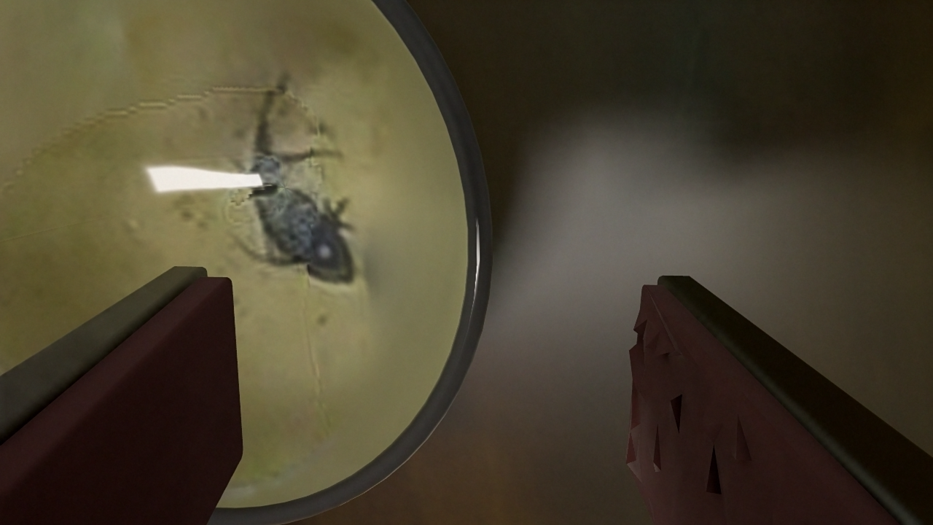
The distance from the fingertips to the surface at (425, 270) is 7.2cm.
The gripper's remaining advance to be level with the surface at (153, 42) is 8.5cm.
In the gripper's forward direction, the gap from the tips to the surface at (251, 259) measures 9.0cm.
I need to move sideways to line up with the surface at (153, 42), and the move is 6.0cm left.
The lateral shift required before the jaws line up with the surface at (251, 259) is 4.5cm left.
